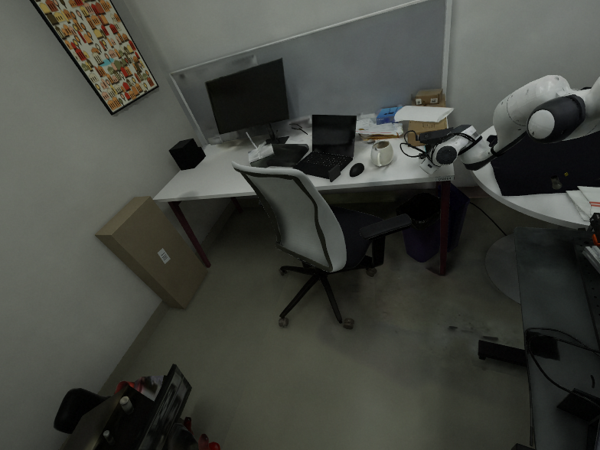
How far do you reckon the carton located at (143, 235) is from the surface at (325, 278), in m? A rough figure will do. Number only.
1.2
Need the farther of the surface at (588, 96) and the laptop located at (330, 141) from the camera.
laptop located at (330, 141)
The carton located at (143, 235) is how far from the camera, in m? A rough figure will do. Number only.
1.8
